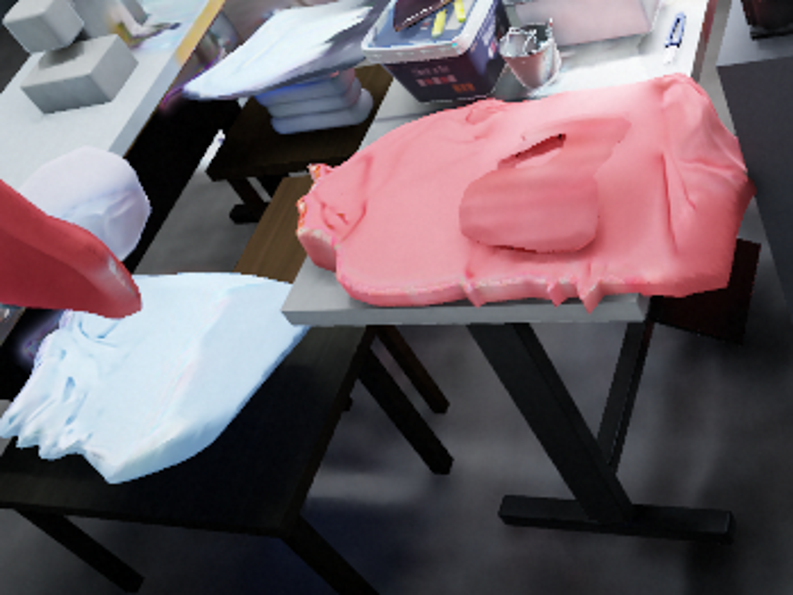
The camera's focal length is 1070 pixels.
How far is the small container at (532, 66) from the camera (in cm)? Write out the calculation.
Real span ≈ 7.9 cm
Edge pixels: (511, 70), (554, 39)
Apparent span = sqrt((554 - 511)^2 + (70 - 39)^2) = 53 px
Depth = focal length * real span / apparent span = 1070 * 7.9 / 53 = 159.5 cm
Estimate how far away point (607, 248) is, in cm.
131.5
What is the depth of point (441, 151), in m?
1.545
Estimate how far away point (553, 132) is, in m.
1.476
